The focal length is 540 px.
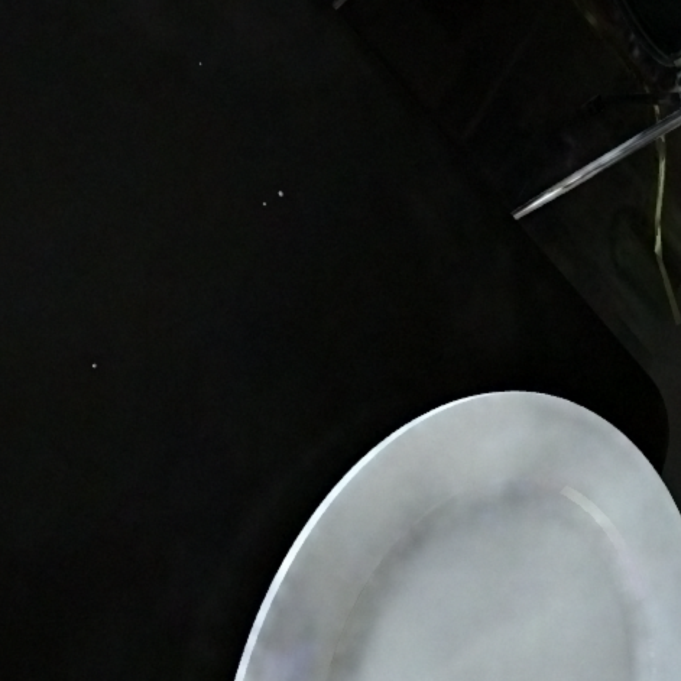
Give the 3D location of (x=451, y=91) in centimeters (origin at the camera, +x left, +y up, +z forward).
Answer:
(-24.0, 54.2, 125.0)

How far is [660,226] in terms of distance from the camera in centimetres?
162.5

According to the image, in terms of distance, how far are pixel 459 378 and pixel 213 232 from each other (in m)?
0.09

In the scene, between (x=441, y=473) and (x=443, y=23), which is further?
(x=443, y=23)

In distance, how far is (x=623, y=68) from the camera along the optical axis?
1.63 metres

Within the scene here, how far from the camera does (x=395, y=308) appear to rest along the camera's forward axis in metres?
0.16

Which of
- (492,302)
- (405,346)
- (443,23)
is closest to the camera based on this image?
(405,346)

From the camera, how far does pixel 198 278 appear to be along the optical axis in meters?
0.13

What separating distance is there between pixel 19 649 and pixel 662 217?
1865 millimetres

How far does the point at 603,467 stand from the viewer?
0.19m

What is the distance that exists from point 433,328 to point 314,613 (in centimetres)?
8.9

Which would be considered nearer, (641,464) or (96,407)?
(96,407)

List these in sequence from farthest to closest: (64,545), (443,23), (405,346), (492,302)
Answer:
(443,23)
(492,302)
(405,346)
(64,545)

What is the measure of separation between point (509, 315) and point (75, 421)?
0.14 metres

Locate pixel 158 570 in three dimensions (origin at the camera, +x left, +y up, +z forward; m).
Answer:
(0.042, -0.053, 0.116)

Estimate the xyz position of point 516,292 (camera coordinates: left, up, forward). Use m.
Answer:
(-0.060, 0.016, 0.192)

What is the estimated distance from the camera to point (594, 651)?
0.18 m

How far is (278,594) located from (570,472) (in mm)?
110

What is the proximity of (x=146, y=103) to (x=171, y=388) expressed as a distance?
2.73 inches

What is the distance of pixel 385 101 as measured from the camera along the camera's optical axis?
0.17 metres

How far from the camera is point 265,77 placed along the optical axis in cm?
15.0

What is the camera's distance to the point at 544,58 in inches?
56.72

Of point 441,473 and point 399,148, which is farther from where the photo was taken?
point 399,148
